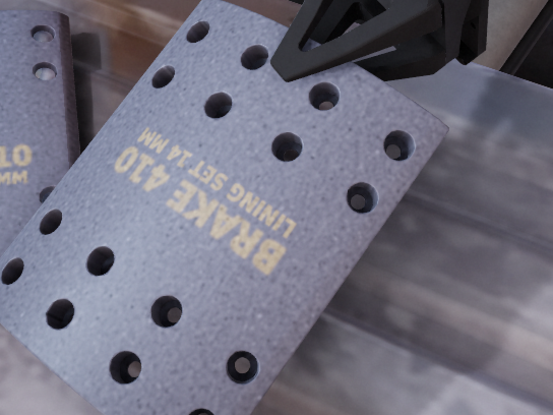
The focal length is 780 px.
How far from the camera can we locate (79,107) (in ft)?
1.647

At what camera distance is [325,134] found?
0.364 meters

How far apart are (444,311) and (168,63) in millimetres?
201

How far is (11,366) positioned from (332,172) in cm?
20.8

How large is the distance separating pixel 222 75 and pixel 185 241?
8.7cm

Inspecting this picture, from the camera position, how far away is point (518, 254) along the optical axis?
1.440ft

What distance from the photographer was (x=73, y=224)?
1.256 feet

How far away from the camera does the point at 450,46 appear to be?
38.8 centimetres

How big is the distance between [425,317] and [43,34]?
0.305 m

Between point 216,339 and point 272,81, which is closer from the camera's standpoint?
point 216,339

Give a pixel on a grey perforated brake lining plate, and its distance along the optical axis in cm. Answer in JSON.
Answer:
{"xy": [226, 214], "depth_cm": 36.0}

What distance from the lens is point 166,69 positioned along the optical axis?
1.345 feet

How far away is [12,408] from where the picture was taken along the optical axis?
413 mm

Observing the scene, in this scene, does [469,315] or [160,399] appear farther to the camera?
[469,315]

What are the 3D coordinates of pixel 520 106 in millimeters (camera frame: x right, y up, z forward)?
(152, 63, 485)

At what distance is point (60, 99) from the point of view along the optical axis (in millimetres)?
485

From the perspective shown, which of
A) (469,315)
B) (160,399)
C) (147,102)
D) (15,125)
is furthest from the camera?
(15,125)

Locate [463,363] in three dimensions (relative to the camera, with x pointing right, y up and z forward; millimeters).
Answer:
(100, -83, 419)
